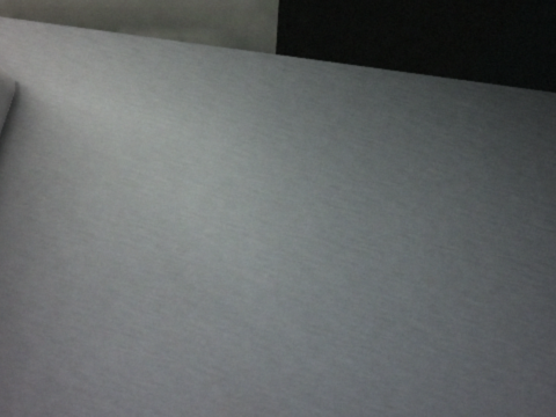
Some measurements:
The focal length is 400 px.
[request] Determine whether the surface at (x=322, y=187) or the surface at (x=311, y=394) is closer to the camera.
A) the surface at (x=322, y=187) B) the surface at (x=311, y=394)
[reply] B)
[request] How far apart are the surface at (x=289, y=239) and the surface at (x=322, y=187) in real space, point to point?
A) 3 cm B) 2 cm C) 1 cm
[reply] A)
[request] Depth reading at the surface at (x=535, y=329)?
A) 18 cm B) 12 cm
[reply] A)
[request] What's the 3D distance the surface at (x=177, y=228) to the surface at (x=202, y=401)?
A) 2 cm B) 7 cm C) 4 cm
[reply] B)
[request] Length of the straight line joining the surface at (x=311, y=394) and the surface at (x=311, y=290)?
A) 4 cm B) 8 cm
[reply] A)
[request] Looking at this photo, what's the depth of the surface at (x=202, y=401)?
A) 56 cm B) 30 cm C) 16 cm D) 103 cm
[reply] C)
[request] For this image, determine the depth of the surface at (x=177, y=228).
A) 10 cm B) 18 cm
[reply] B)
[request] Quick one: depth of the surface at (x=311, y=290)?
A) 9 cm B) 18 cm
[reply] B)
